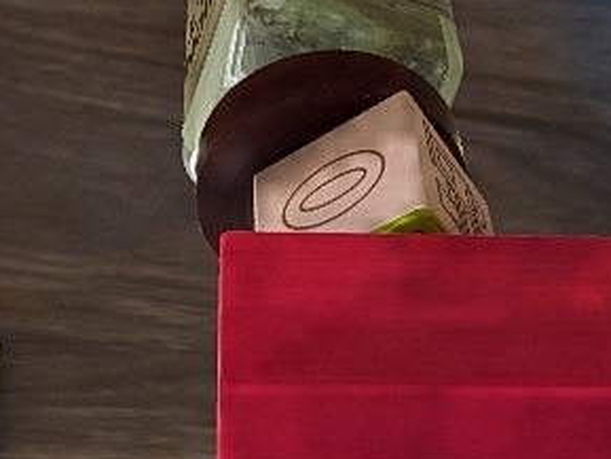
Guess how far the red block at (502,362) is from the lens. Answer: around 165 millimeters
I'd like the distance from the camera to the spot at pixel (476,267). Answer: around 179 millimeters
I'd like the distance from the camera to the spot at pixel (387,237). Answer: around 183 millimeters
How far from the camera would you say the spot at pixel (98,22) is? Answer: around 317 millimeters
